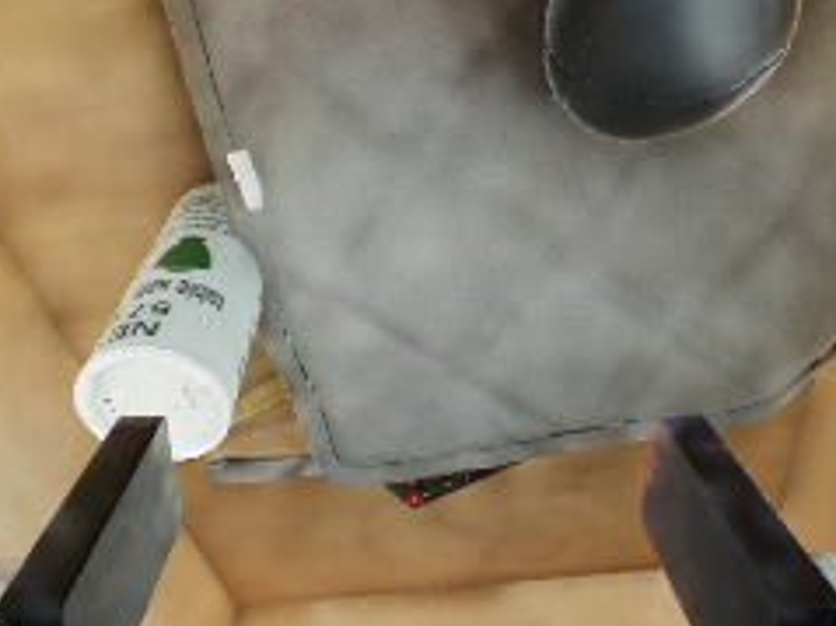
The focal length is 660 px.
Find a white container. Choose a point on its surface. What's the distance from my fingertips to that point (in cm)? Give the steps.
Where the fingertips would meet: pixel (409, 435), depth ≈ 11.5 cm
White container: pixel (204, 278), depth ≈ 19.8 cm
Ahead = object depth − fingertip depth = 19.8 − 11.5 = 8.3 cm
Right of the fingertips ≈ -5.9 cm
Down from the fingertips ≈ -3.0 cm
Straight-line distance = √(ahead² + right² + down²) = √(8.3² + (-5.9)² + (-3.0)²) = 10.6 cm
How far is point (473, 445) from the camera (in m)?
0.248
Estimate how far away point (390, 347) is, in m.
0.234
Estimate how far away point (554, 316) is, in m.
0.233
